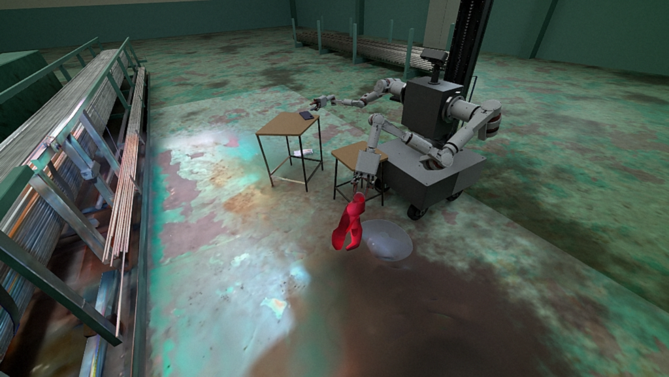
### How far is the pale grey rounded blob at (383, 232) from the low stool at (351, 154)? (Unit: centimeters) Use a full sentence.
Measured point to point, the pale grey rounded blob at (383, 232) and the low stool at (351, 154) are 56 cm apart.

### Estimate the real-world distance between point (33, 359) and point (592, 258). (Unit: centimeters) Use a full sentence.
The direct distance between point (33, 359) and point (592, 258) works out to 293 cm.

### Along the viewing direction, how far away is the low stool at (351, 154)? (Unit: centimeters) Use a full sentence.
The distance between the lens and the low stool at (351, 154) is 168 cm.

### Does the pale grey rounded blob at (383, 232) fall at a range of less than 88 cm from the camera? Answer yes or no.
no

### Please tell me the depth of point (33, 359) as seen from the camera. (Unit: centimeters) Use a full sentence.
Point (33, 359) is at a depth of 113 cm.

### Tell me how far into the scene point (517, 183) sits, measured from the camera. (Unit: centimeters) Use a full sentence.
The distance from the camera to point (517, 183) is 205 cm.

